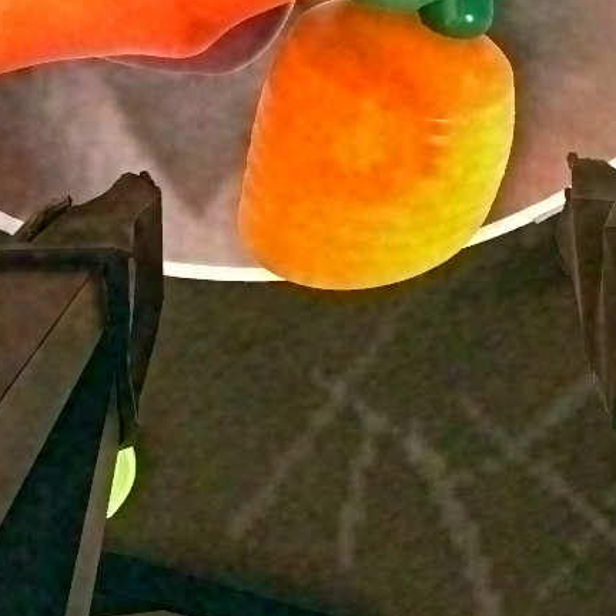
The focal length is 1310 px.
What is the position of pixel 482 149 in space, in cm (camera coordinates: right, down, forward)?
(2.2, -2.0, 16.7)

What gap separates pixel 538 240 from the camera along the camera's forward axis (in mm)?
277

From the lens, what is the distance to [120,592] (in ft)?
1.256

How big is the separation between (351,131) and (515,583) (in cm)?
27.4

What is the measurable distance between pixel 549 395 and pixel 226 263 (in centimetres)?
15.8

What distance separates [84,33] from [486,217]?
0.067 m

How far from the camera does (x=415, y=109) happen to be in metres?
0.161

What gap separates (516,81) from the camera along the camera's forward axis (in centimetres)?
19.4

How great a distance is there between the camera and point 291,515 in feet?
1.176

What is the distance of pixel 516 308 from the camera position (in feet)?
0.968

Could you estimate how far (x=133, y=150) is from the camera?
19.4 cm

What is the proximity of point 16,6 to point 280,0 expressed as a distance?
3.0 cm

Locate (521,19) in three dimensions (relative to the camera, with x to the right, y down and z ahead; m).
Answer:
(0.032, -0.043, 0.195)

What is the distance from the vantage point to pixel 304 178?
0.168 m

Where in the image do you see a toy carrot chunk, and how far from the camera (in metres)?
(388, 193), 0.165 metres
